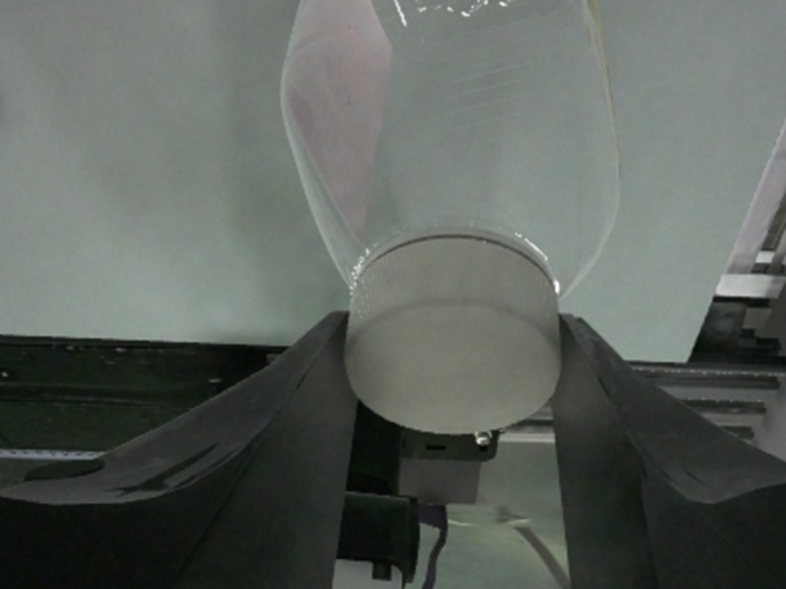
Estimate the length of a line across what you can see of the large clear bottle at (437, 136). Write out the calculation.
Actual size ≈ 7.5 cm
Edges: (289, 136), (616, 136)
Size in the image = 616 - 289 = 327 px
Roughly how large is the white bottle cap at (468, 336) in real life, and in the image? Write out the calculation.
Actual size ≈ 3.9 cm
Edges: (346, 336), (559, 336)
Size in the image = 559 - 346 = 213 px
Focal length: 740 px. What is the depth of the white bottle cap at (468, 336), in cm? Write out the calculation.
Distance from the camera = focal length · actual size / size in the image = 740 · 3.9 / 213 = 13.5 cm
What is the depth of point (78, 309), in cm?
48.2
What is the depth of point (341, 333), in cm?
13.9
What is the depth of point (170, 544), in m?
0.062
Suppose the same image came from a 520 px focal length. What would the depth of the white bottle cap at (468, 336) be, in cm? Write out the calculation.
Distance from the camera = focal length · actual size / size in the image = 520 · 3.9 / 213 = 9.5 cm
